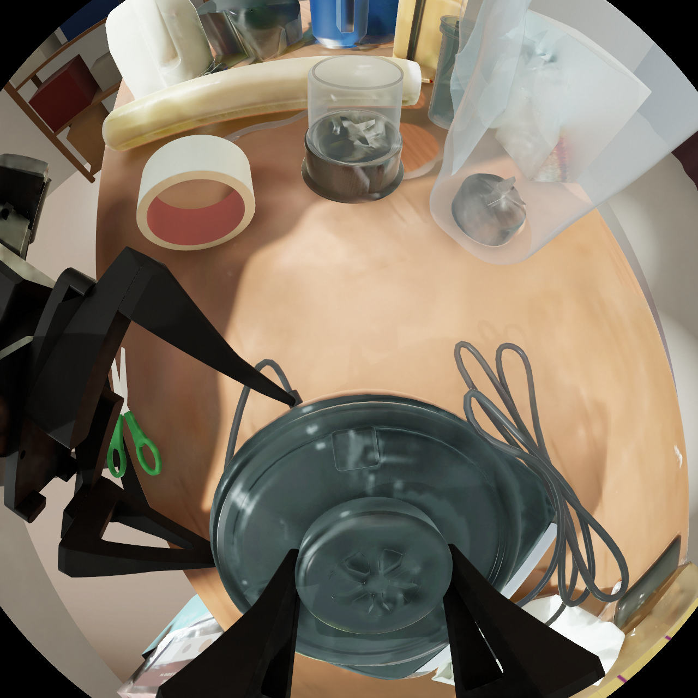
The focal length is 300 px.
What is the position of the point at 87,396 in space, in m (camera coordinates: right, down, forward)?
(-0.085, 0.015, 0.070)

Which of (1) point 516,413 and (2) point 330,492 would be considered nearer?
(2) point 330,492

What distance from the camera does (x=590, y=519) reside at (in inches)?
3.17

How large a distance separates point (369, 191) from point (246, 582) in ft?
0.94

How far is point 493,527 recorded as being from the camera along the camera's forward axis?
100 mm

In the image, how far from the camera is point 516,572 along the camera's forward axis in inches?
3.83

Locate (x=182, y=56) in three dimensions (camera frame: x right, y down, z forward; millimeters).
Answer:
(-241, -424, 234)

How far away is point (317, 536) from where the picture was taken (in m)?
0.09

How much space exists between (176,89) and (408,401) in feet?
1.32

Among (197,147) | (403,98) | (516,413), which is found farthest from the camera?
(403,98)

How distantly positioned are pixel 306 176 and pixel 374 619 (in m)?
0.32

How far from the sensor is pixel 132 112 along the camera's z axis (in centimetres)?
21.3

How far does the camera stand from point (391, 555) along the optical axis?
8.5cm

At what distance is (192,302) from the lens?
86mm

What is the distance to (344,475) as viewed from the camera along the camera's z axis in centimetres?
10.4
